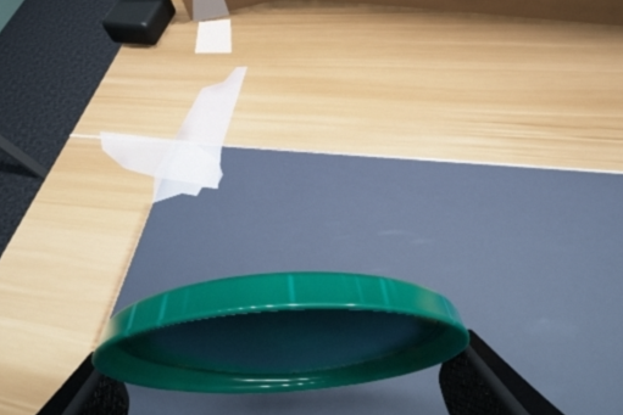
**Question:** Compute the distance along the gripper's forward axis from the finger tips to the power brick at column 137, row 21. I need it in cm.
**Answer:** Still 27.6 centimetres.

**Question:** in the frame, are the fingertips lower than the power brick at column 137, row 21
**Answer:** Yes.

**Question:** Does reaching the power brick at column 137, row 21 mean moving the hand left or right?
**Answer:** Easy: left.

